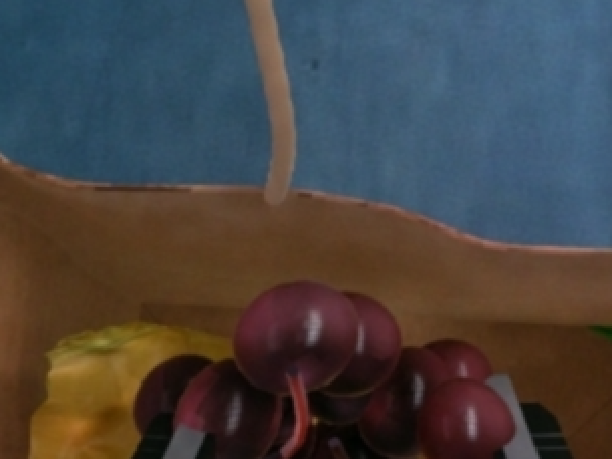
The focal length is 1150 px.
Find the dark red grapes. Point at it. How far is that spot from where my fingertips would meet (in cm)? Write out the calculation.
Where the fingertips would meet: at (352, 433), depth ≈ 20.7 cm
Dark red grapes: at (397, 421), depth ≈ 19.6 cm
Forward = object depth - fingertip depth = 19.6 - 20.7 = -1.1 cm
Right of the fingertips ≈ 0.8 cm
Down from the fingertips ≈ -0.5 cm
Distance = sqrt(forward^2 + right^2 + down^2) = sqrt((-1.1)^2 + 0.8^2 + (-0.5)^2) = 1.4 cm
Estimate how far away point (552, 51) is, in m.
0.47
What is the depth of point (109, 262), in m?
0.35
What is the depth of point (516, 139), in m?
0.46
